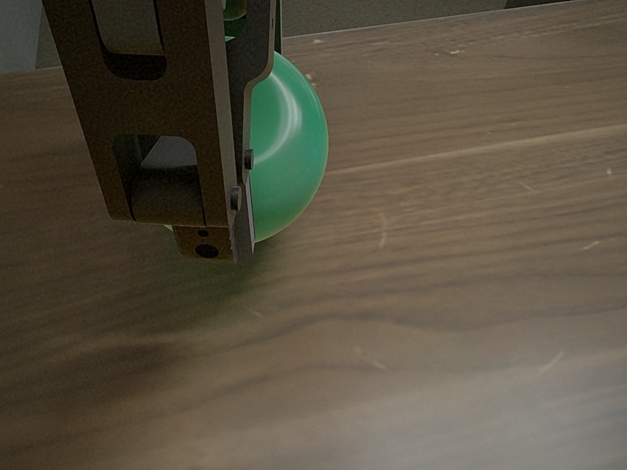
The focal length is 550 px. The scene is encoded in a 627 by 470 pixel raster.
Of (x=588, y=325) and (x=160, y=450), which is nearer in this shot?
(x=160, y=450)

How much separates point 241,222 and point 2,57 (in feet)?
5.045

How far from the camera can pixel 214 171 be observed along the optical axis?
9.9cm

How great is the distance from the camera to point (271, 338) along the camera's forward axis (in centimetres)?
19.7

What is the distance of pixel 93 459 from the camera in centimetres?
16.9

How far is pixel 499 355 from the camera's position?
7.73 inches

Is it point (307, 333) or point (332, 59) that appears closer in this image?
point (307, 333)

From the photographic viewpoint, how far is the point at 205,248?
150 mm

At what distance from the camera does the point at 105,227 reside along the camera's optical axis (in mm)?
225

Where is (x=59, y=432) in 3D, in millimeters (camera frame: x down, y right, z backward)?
(64, -82, -174)

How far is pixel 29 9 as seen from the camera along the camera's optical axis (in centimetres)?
171.3

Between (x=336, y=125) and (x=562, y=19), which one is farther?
(x=562, y=19)

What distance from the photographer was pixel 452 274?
21.7 cm

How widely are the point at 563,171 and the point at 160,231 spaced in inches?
7.10

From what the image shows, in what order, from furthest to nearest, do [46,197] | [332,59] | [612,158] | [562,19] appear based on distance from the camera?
[562,19], [332,59], [612,158], [46,197]

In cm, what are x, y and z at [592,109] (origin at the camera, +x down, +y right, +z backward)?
(-6.3, 13.9, -28.0)

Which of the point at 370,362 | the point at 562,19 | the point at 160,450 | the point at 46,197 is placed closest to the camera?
the point at 160,450

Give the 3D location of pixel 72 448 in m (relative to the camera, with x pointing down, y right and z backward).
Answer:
(0.068, -0.076, -0.171)

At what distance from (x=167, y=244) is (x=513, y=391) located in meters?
0.140

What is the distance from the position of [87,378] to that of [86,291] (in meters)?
0.036

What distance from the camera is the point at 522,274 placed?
218 millimetres

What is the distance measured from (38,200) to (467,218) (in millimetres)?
184

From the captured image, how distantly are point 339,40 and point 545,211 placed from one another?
0.150 metres
